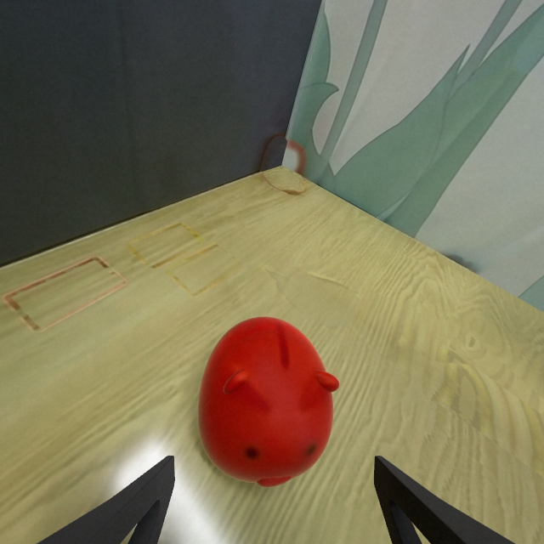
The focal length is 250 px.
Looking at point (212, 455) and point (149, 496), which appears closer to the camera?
point (149, 496)

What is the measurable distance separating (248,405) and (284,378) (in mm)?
27

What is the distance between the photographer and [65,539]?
0.062m

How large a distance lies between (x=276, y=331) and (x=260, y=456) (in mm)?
76

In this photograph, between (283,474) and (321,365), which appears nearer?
(283,474)

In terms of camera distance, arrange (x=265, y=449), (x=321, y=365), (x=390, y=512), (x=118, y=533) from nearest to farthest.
1. (x=118, y=533)
2. (x=390, y=512)
3. (x=265, y=449)
4. (x=321, y=365)

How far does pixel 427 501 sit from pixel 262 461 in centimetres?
9.7

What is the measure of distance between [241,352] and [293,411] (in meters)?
0.049

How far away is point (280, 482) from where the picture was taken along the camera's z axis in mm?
154

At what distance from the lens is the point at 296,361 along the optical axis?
0.169m

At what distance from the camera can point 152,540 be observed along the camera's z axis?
3.56 inches

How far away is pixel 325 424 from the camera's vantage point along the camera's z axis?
0.533 feet

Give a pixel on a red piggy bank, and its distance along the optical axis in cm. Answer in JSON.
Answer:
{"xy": [257, 391], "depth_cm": 15.3}

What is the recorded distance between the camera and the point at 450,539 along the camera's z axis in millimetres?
65

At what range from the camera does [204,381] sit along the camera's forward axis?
17.8 cm

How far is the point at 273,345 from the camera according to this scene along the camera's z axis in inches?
6.76

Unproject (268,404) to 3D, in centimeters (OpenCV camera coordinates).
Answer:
(-0.2, 8.0, 15.0)

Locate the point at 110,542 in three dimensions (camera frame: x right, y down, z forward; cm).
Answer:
(-4.5, 7.5, 6.8)
